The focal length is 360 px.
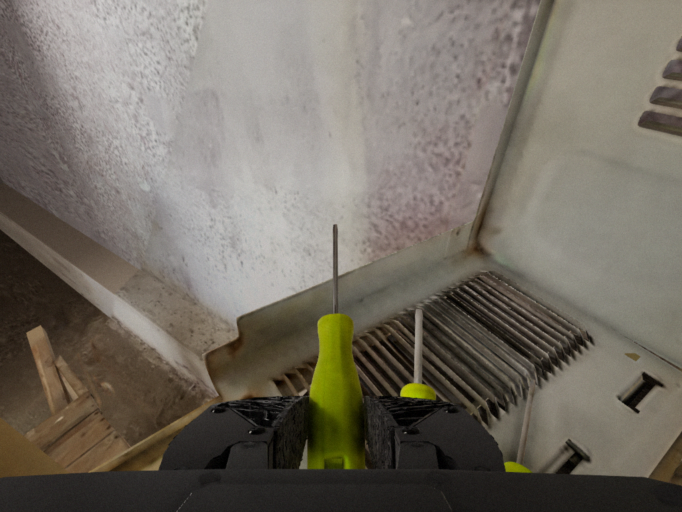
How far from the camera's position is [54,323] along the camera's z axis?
136.8 cm

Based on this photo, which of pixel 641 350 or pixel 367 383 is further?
pixel 641 350

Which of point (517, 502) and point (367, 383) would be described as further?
point (367, 383)

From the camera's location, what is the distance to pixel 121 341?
51.10 inches

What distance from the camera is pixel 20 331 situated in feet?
4.398

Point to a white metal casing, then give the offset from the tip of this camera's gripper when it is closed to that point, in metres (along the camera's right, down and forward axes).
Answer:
(553, 231), offset (0.182, -0.089, 0.146)

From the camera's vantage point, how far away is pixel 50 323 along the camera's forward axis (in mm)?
1368

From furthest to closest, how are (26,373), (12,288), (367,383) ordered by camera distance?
(12,288), (26,373), (367,383)

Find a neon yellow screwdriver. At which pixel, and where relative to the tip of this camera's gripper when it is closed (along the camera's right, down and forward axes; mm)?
[333, 397], offset (-1, -10, -14)

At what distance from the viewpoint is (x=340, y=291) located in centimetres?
29.2

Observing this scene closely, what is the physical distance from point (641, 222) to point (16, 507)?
1.076ft

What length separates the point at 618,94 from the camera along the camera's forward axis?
24.3 cm

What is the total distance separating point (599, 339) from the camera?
28.5cm

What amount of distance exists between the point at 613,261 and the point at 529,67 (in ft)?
0.534

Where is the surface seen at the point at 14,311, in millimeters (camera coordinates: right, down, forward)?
(-1282, 218, 1422)

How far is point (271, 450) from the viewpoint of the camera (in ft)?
0.299

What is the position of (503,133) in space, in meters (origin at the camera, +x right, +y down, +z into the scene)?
(0.138, -0.104, 0.308)

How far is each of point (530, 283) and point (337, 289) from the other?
0.741ft

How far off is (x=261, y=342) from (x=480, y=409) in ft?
0.538
